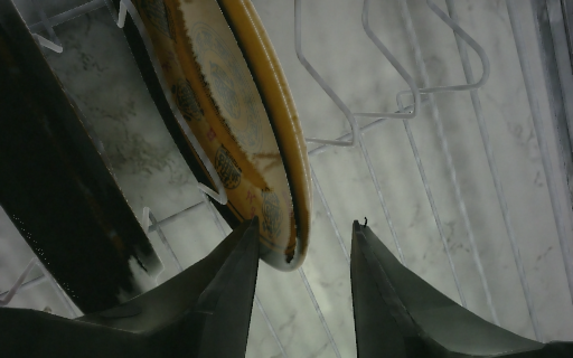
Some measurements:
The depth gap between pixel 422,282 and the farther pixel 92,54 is 13.3 centimeters.
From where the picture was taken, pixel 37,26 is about 19.5 centimeters away.
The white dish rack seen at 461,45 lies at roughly 20.6 centimeters from the camera.
